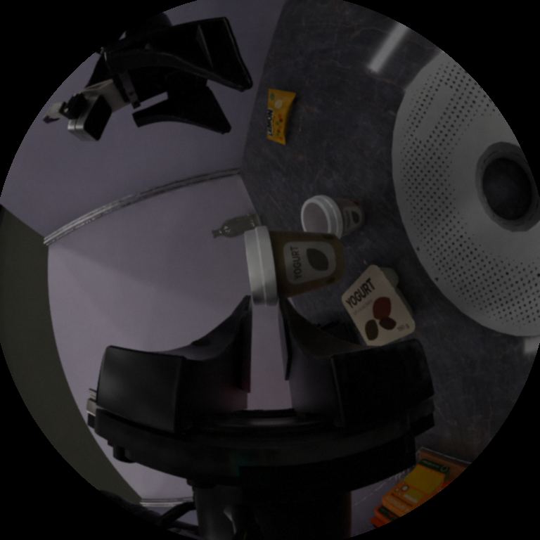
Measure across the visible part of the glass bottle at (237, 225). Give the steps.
True size ≈ 16.2 cm
Opposite edges: (212, 233), (260, 220)
Size in pixels = √((260 − 212)² + (233 − 220)²) = 50 px
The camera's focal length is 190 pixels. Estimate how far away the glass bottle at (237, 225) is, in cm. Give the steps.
Depth = focal length × true size / size in pixels = 190 × 16.2 / 50 = 61.6 cm
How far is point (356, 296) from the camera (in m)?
0.253
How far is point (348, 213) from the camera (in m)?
0.223
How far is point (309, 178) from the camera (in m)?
0.330
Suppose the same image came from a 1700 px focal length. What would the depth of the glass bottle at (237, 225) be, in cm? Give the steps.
Depth = focal length × true size / size in pixels = 1700 × 16.2 / 50 = 550.8 cm
